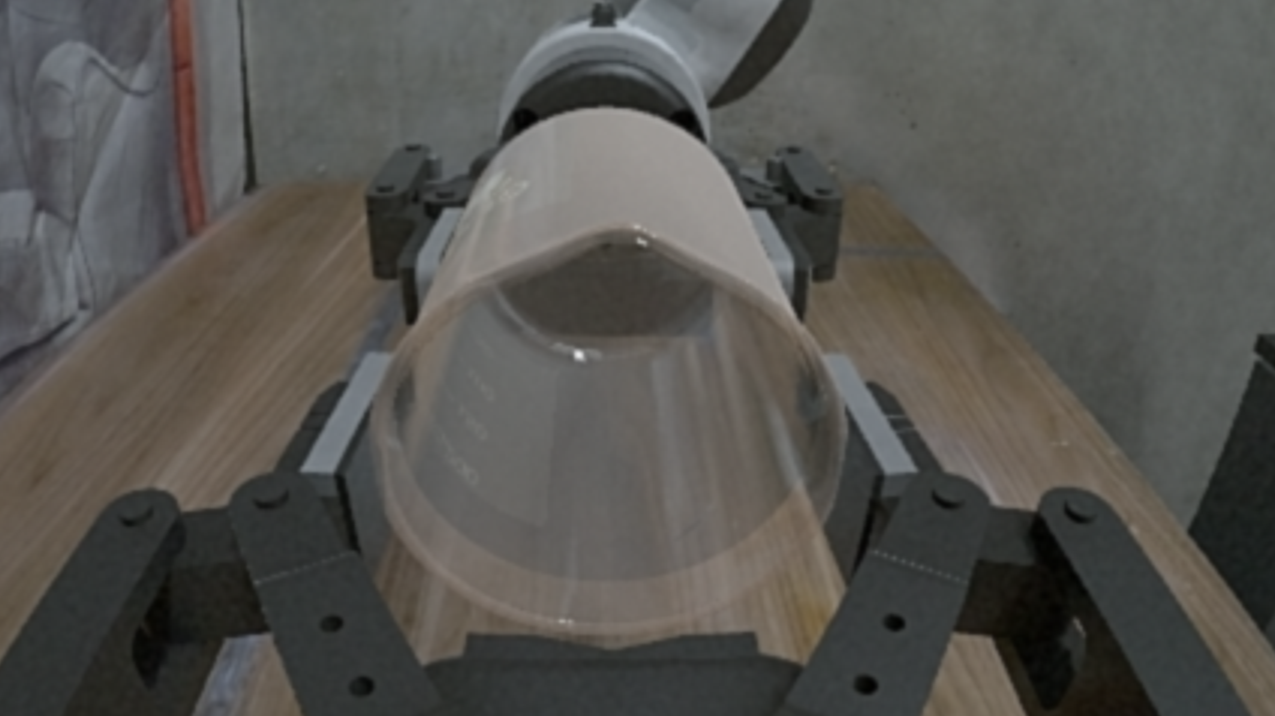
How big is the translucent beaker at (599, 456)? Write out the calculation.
Real size: about 8.9 cm
Opposite edges: (518, 622), (733, 184)
Size in the image = sqrt((733 - 518)^2 + (622 - 184)^2) = 488 px
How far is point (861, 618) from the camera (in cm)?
7.6
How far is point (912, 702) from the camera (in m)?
0.066
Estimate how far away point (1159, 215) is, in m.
0.925
